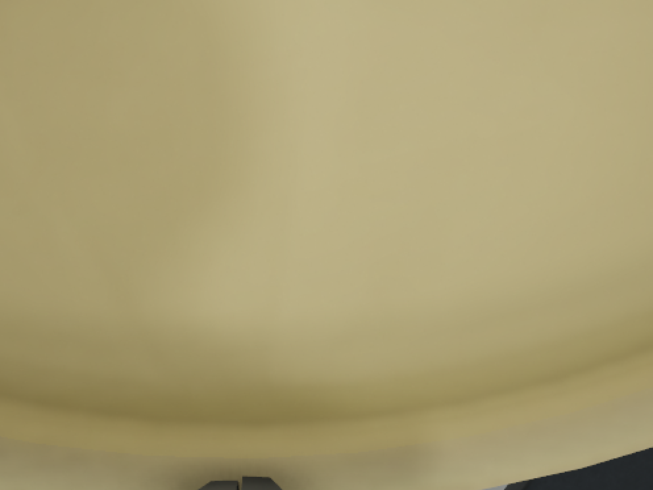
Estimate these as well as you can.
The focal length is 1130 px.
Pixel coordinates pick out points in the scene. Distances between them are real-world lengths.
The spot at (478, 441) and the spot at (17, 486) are 4.7 cm apart.
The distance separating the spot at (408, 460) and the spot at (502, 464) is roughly 1.0 cm.
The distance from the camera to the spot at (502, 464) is 11.6 cm.
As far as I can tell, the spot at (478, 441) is 11.5 cm from the camera.
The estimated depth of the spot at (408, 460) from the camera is 11.5 cm.
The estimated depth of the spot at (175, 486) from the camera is 11.5 cm.
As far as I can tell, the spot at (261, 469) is 11.5 cm from the camera.
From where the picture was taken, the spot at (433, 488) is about 11.6 cm away.
